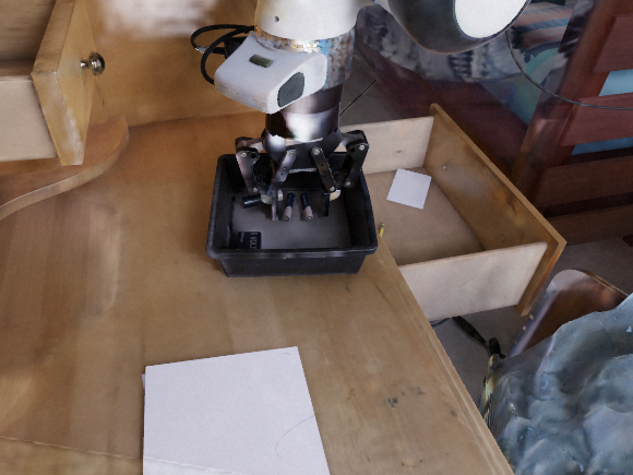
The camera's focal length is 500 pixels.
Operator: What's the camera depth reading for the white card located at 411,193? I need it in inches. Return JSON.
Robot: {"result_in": 34.9}
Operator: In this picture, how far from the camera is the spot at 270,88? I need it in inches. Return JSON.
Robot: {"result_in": 15.5}
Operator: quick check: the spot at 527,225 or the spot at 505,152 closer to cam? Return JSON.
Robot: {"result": "spot at 527,225"}
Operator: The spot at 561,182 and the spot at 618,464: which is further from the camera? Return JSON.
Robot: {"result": "spot at 561,182"}
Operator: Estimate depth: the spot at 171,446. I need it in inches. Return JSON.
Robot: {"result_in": 15.2}
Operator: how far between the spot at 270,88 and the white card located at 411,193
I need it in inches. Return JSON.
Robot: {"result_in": 21.1}
